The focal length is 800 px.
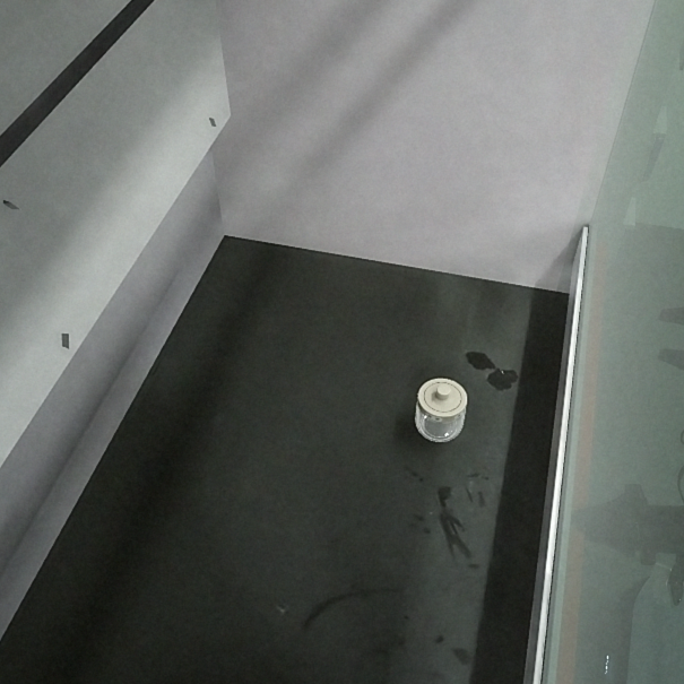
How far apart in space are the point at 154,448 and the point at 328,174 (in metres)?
0.596

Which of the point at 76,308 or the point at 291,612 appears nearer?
the point at 76,308

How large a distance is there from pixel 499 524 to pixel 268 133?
0.801 meters

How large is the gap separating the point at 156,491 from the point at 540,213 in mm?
826

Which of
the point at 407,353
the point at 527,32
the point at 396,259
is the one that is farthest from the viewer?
the point at 396,259

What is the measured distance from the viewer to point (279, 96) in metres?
1.408

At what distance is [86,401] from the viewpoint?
1.232m

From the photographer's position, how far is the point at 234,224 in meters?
1.661

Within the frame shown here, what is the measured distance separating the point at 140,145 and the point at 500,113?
0.586m

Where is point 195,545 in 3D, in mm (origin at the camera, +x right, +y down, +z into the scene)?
(-223, 309, 1210)

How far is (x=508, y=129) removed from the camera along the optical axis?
134.1cm

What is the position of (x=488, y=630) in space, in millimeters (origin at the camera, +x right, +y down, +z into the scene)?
(207, 405, 1120)

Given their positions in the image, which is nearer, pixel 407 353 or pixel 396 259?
pixel 407 353

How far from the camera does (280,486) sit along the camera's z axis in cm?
127.8

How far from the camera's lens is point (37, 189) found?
920mm

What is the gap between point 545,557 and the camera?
3.345 feet

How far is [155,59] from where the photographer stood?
44.77 inches

